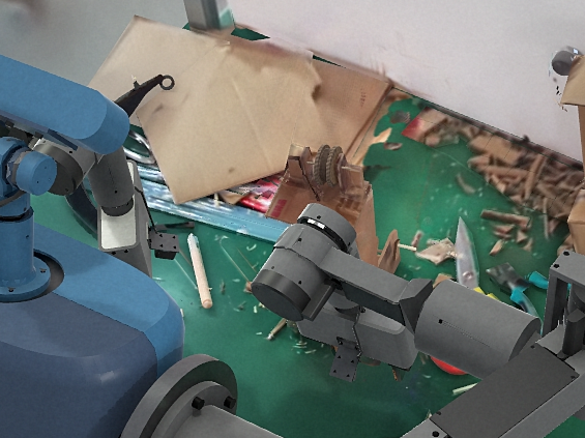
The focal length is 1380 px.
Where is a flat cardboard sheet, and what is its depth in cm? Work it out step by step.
Pixel: (213, 121)
Endpoints: (148, 141), (304, 91)
Size in the image = √((304 − 148)² + (141 − 91)²) = 164 px
True size ≈ 23.4 cm
Depth = focal length × true size ÷ size in the image = 1380 × 23.4 ÷ 164 = 196.9 cm
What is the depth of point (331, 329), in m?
1.478
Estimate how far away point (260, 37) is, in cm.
207.2
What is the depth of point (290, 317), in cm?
130.5
